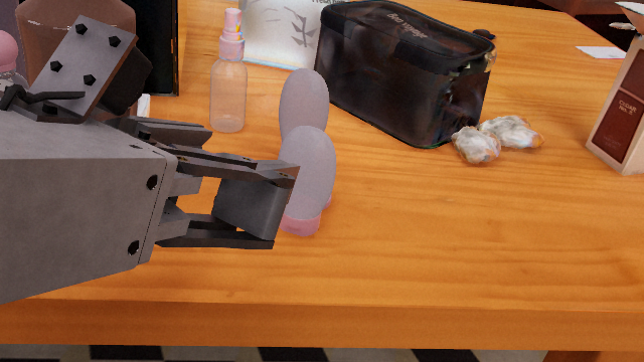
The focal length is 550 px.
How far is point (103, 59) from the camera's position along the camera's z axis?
188mm

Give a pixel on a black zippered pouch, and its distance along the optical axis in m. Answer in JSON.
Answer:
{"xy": [396, 58], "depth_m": 0.516}

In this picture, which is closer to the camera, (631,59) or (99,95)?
(99,95)

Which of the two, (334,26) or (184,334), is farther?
(334,26)

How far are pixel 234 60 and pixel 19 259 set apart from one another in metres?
0.358

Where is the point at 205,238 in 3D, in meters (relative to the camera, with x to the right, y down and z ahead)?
(-0.045, 0.022, 0.214)

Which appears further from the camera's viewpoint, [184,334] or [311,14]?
[311,14]

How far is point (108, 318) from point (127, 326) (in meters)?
0.013

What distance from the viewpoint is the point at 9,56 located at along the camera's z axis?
364 millimetres

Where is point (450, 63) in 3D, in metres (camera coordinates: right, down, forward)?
(0.114, -0.104, 0.489)

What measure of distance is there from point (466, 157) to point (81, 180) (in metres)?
0.420

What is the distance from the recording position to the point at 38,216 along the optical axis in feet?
0.460

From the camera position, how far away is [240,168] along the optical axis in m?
0.218

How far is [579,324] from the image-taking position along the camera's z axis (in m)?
0.381

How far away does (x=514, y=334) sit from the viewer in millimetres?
380

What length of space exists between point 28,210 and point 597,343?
0.390 metres

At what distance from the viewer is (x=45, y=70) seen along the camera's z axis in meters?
0.193

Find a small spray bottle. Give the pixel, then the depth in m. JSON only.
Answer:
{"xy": [233, 86], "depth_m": 0.482}

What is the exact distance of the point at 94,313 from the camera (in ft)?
1.085
